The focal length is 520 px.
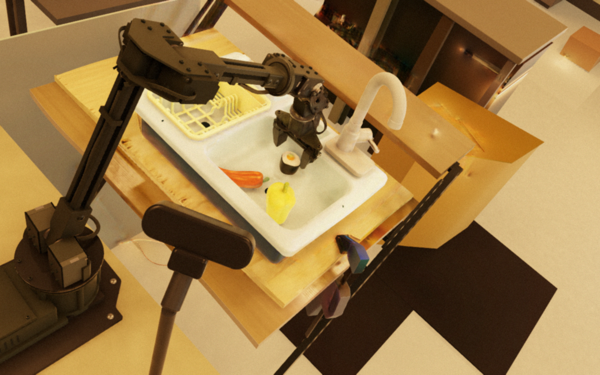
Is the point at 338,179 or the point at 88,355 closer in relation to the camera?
the point at 88,355

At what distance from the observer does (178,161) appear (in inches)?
33.19

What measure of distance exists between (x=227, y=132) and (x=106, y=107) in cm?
33.2

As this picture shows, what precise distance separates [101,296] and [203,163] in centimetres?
23.6

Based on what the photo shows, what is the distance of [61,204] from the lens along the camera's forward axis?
0.577 m

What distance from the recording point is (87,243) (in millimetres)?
651

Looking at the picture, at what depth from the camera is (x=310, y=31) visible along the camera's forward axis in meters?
1.129

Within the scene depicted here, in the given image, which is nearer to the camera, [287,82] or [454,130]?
[287,82]

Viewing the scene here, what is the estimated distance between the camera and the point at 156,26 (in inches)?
20.41

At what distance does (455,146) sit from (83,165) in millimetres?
705

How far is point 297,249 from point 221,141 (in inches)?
9.11

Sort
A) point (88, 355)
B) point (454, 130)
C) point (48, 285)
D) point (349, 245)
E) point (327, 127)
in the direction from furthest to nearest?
point (454, 130) > point (327, 127) > point (349, 245) > point (88, 355) > point (48, 285)

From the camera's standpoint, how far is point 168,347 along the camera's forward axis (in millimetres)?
692

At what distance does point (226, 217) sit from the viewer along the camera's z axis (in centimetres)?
82.3

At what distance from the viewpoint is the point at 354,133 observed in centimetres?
85.0

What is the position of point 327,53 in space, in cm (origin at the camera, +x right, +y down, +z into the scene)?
(5.9, -28.5, 109.1)

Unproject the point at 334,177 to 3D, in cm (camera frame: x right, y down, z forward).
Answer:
(5.9, -1.6, 86.8)
